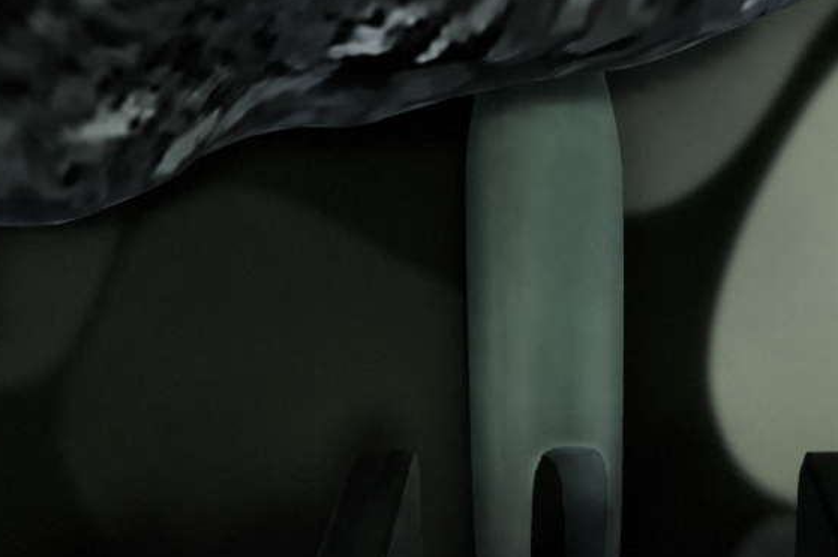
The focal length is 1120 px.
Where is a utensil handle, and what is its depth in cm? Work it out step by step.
Position in the image: (571, 291)
Opposite edges: (469, 377), (623, 374)
Size in the image = √((623 − 469)² + (377 − 374)²) = 154 px
True size ≈ 2.3 cm
Distance = focal length × true size ÷ size in the image = 1120 × 2.3 ÷ 154 = 16.7 cm
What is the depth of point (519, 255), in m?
0.159
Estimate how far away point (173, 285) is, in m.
0.163
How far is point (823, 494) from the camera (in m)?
0.103
